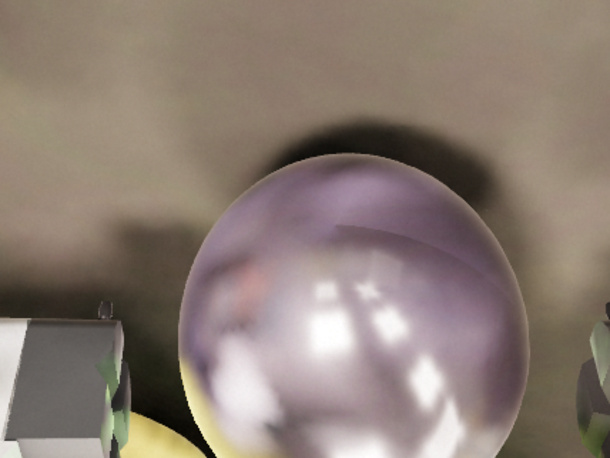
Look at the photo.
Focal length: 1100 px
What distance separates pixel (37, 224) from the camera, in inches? 6.0
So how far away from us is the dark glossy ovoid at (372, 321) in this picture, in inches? 4.0
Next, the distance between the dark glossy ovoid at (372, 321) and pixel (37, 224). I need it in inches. 2.6
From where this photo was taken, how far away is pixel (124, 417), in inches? 4.9
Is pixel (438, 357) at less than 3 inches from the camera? no
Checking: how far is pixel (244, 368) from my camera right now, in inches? 4.2
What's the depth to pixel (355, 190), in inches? 4.2
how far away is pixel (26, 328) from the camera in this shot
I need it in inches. 4.6
